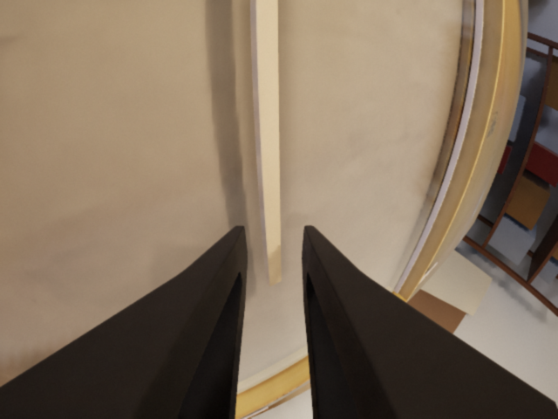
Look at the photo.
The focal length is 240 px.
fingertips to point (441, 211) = 7 inches
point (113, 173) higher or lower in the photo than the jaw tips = higher
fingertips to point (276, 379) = 7 inches
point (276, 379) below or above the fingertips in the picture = below
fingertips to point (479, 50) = 8 inches
